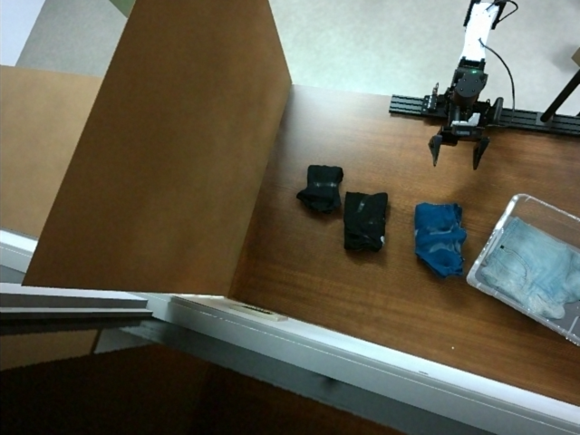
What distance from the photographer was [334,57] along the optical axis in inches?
85.74

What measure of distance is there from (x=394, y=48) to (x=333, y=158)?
1.27 m

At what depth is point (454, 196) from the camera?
1.11m

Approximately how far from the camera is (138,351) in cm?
51.1

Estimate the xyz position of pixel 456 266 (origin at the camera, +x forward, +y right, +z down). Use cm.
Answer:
(97.2, 44.8, 13.3)

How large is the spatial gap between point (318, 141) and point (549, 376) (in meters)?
0.94

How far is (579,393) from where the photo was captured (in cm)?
92.1

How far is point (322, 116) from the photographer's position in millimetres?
1273

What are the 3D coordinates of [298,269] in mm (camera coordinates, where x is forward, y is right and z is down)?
(1156, 28, 167)

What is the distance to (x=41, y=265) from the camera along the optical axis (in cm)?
47.6

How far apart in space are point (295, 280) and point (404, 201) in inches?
16.71

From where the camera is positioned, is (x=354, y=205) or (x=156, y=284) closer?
(x=156, y=284)

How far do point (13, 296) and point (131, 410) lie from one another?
0.32 metres

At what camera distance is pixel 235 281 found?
1193 millimetres

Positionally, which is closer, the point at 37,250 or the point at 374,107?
the point at 37,250

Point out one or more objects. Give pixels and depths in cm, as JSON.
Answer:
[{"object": "blue folded garment", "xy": [439, 225], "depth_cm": 103.0}, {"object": "small black folded garment", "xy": [322, 180], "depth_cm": 118.0}]

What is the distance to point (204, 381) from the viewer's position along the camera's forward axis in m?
0.46

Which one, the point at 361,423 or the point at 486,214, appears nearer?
the point at 361,423
